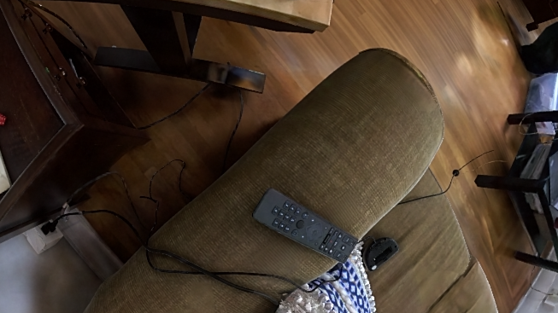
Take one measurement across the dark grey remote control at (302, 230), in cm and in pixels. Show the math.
True size ~ 4.6 cm
Edge pixels: (296, 242), (313, 212)
Apparent size = sqrt((313 - 296)**2 + (242 - 212)**2) = 34 px
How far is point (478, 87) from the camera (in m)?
1.383
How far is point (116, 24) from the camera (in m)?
0.998
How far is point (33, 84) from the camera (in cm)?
37.1
